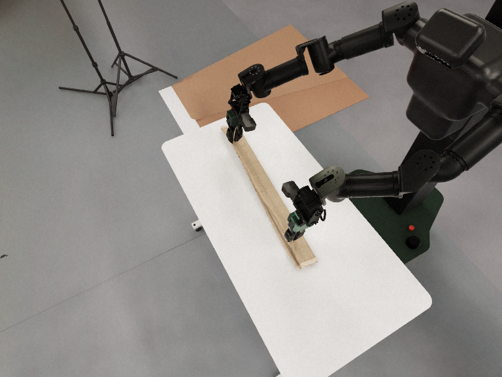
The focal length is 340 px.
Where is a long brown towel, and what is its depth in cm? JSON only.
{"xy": [299, 250], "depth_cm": 128.0}
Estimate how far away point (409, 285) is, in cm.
122.2
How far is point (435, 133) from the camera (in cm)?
121.0
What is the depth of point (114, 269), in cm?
211.9
